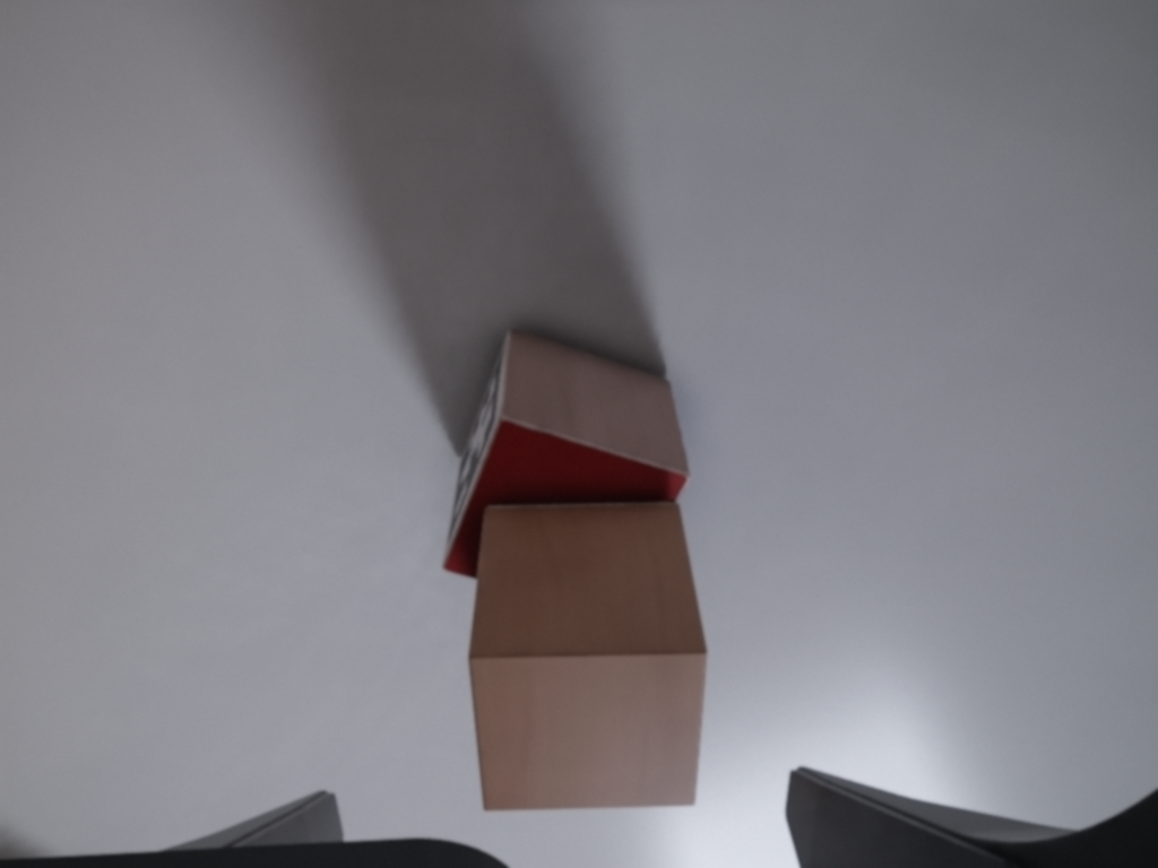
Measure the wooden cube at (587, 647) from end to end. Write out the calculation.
Real size ≈ 5.6 cm
Opposite edges: (583, 504), (592, 809)
Apparent size = √((592 - 583)² + (809 - 504)²) = 305 px
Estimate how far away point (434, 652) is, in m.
0.265
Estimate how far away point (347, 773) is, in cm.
29.0
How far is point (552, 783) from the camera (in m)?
0.165
